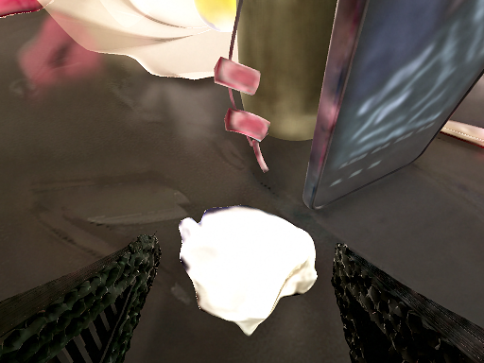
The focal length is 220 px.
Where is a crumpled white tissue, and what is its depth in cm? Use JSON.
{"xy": [243, 241], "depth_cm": 9.2}
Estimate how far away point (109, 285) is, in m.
0.070
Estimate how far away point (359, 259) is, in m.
0.083
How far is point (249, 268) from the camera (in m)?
0.083
